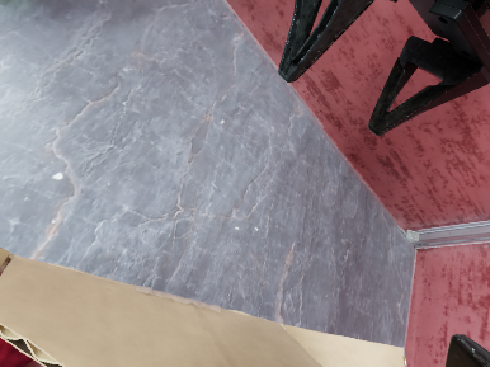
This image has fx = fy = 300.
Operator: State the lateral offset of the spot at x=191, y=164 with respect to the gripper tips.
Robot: 103 millimeters left.
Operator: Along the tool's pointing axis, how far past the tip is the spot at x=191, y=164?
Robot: 249 millimeters.
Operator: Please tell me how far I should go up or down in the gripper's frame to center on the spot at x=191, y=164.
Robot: 31 millimeters down.
